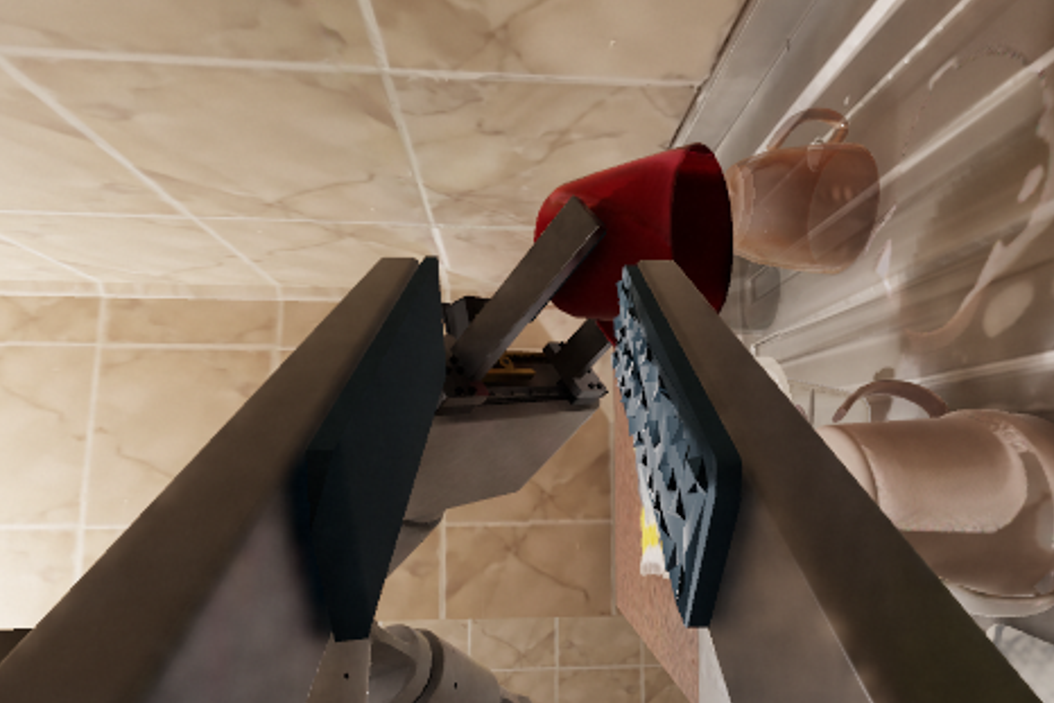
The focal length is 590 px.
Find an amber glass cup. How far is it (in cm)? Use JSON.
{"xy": [833, 179], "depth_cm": 36.7}
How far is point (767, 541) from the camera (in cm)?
3.9
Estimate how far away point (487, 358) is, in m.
0.260
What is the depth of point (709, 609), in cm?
5.0
